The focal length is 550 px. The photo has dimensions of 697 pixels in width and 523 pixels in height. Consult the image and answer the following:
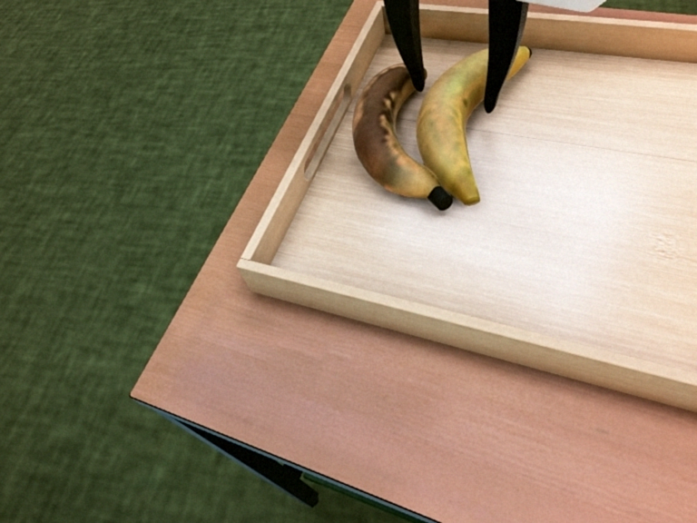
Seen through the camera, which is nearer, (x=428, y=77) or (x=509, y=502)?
(x=509, y=502)

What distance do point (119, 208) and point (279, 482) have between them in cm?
72.4

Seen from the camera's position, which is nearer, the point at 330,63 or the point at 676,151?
the point at 676,151

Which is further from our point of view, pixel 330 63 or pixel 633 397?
pixel 330 63

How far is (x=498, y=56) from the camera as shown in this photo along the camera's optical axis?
0.384m

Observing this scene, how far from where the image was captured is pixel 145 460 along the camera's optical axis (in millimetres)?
830

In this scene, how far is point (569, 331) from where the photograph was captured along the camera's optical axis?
0.347m

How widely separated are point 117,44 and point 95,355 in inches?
34.65

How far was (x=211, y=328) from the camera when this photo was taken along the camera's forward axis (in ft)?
1.306

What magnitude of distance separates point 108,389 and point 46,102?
2.672 feet

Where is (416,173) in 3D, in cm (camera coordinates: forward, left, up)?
(40.0, -4.9, 6.3)

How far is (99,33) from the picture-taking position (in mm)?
1466

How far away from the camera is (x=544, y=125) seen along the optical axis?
1.440 feet

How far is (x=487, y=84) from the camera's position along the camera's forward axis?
0.412 metres

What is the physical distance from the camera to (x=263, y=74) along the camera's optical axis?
126.5 cm

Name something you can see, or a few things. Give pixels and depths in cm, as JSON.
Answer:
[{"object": "yellow banana", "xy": [446, 159], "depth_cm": 40.0}, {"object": "browned banana", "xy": [372, 101], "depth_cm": 43.6}]

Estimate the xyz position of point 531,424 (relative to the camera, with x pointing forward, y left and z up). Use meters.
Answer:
(0.328, -0.108, -0.097)

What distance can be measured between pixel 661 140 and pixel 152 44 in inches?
51.60
